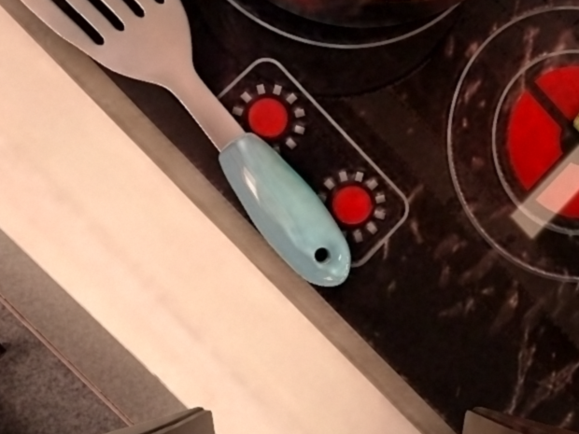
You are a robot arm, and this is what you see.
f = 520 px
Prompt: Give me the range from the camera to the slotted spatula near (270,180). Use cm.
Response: roughly 15.0 cm

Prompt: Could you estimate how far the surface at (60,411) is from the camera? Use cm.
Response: roughly 78.8 cm

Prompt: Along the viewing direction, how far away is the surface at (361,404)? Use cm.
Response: roughly 16.5 cm

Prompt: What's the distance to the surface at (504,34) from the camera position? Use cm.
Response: roughly 16.4 cm

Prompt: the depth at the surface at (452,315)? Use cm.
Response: roughly 16.3 cm

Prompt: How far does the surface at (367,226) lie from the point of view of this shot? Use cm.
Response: roughly 16.1 cm

